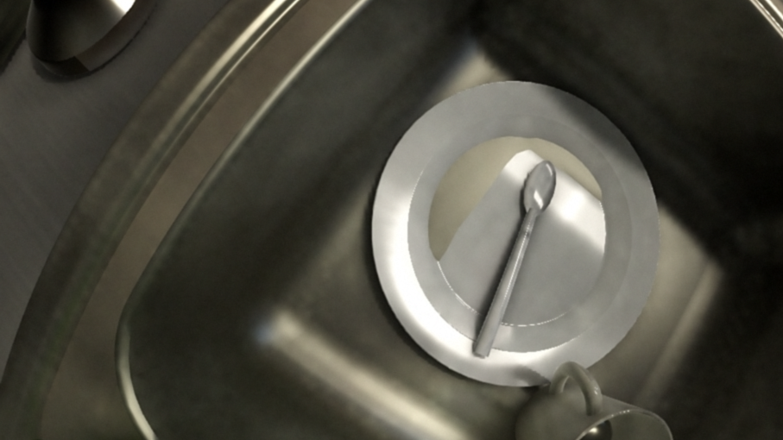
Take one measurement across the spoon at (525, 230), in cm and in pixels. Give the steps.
True span ≈ 16.4 cm
Edge pixels: (486, 356), (548, 160)
Span in the image = √((548 - 486)² + (356 - 160)²) = 206 px
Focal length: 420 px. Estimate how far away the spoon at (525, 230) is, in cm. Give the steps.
Distance from the camera = focal length × true span / span in the image = 420 × 16.4 / 206 = 33.4 cm
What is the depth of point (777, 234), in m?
0.33
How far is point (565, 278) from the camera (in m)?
0.34
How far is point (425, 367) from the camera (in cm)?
31.6
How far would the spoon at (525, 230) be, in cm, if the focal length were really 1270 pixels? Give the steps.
Distance from the camera = focal length × true span / span in the image = 1270 × 16.4 / 206 = 101.1 cm
